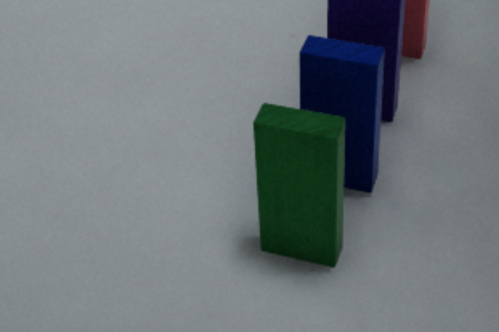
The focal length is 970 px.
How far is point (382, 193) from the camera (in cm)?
25.1
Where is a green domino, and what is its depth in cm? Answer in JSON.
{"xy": [302, 177], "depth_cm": 21.7}
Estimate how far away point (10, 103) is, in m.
0.292
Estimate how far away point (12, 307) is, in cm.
23.3
